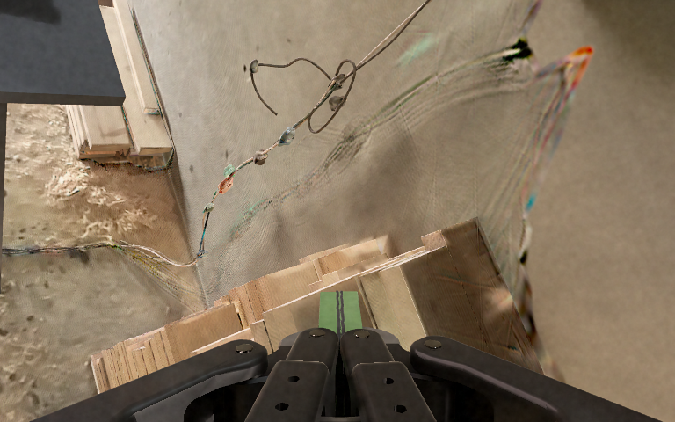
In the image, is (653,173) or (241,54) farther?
(241,54)

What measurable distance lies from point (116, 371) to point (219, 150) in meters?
0.523

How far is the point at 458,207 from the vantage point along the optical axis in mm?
521

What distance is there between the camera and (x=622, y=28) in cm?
37.2

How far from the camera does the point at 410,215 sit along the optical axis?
0.578 m

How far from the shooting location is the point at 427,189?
1.805ft

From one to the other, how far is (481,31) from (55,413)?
1.692 feet

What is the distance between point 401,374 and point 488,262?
42.6cm

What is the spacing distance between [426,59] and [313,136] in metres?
0.252

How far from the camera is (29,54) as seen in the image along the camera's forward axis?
23.6 centimetres

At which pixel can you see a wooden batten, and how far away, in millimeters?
(120, 12), 1136 millimeters

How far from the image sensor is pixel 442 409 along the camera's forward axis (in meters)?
0.097

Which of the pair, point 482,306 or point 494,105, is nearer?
point 482,306

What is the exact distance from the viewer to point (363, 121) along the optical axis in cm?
61.4

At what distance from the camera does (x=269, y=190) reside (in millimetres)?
823

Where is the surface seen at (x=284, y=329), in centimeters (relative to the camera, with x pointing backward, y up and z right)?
(-36.0, -10.8, -4.9)

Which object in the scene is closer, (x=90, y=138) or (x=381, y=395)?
(x=381, y=395)

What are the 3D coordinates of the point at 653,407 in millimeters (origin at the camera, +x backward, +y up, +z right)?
(-400, -200, 322)

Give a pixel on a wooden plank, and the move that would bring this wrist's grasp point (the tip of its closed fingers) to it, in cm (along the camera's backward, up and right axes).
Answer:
[508,345], offset (-28.5, -10.8, 19.0)
